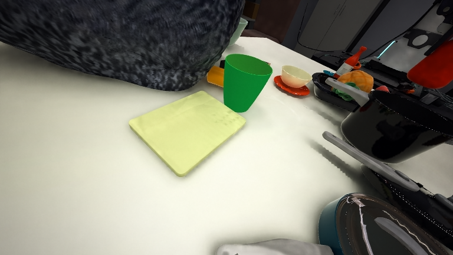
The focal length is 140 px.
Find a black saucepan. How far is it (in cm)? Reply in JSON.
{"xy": [378, 130], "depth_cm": 22.2}
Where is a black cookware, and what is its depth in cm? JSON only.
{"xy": [417, 198], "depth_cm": 15.5}
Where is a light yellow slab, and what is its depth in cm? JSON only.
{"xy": [168, 126], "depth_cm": 19.2}
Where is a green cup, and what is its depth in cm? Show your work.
Location: (238, 97)
Edges: (224, 71), (260, 93)
Span in pixels = √((260 - 224)² + (93 - 71)²) = 42 px
Real span ≈ 6.7 cm
Distance = focal length × real span / span in pixels = 140 × 6.7 / 42 = 22.3 cm
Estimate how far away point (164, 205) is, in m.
0.135
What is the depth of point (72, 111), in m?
0.187
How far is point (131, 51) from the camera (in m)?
0.208
